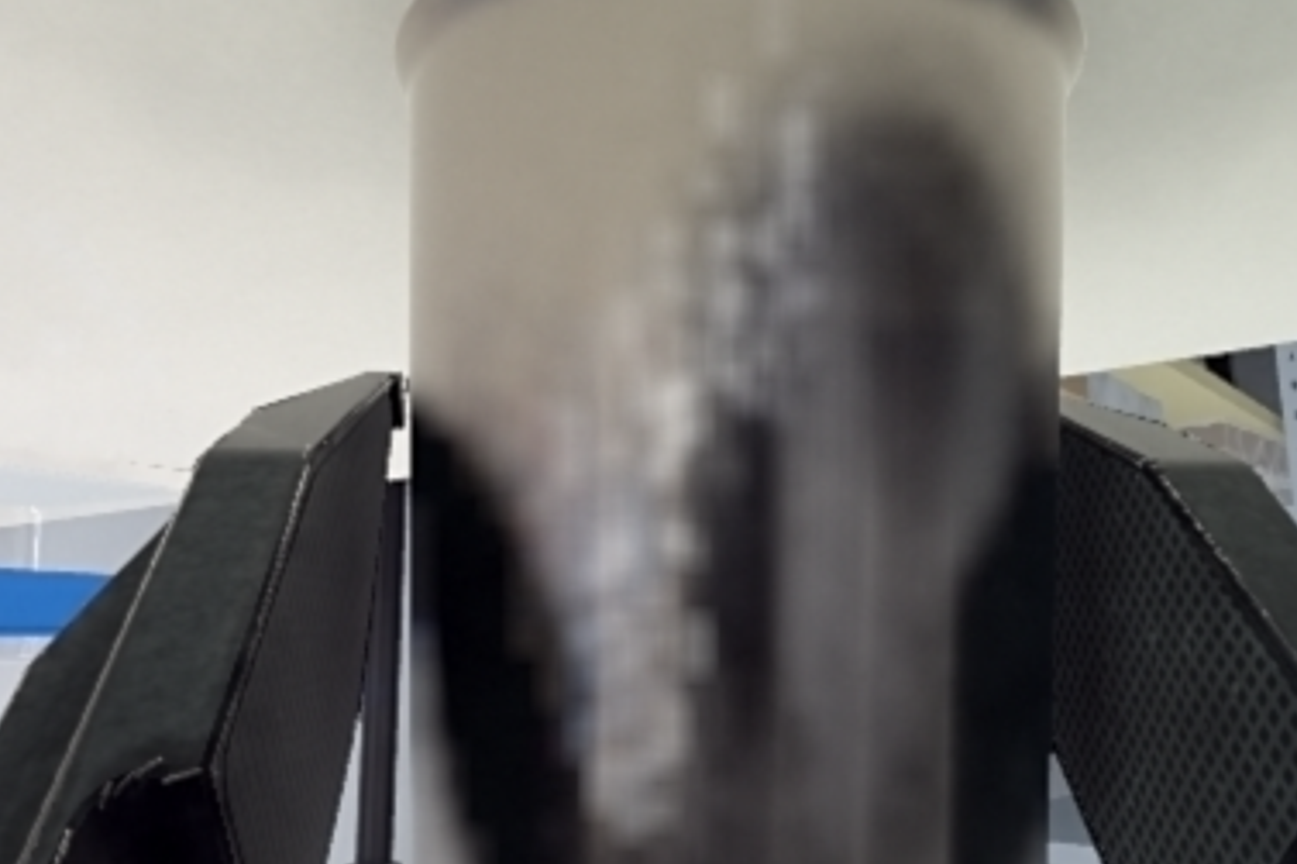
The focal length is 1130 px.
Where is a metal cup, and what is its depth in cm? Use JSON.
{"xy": [848, 507], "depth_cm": 7.1}
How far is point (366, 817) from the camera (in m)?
0.64
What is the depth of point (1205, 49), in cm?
11.5
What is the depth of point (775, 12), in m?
0.07
